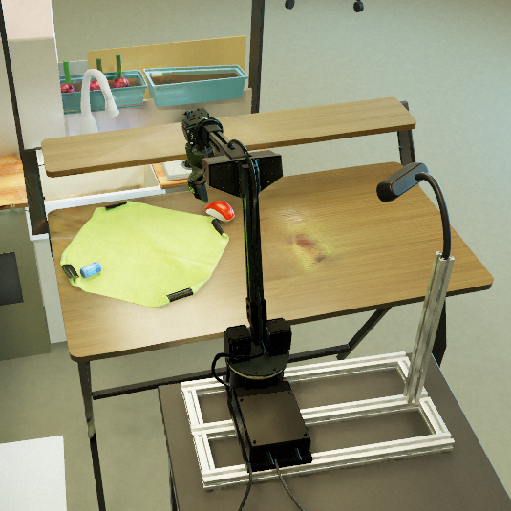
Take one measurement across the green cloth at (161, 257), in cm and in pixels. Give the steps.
Physical size ≈ 29.3 cm
Endpoints: (71, 240), (214, 268)
Size in pixels = sqrt((214 - 71)^2 + (268 - 240)^2) = 146 px
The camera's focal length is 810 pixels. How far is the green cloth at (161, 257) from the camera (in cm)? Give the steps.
Depth = focal length * physical size / size in pixels = 810 * 29.3 / 146 = 162.6 cm
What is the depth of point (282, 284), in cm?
150.0
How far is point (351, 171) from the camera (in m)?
1.80
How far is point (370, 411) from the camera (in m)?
1.25
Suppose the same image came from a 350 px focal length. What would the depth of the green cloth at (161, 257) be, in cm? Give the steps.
Depth = focal length * physical size / size in pixels = 350 * 29.3 / 146 = 70.2 cm
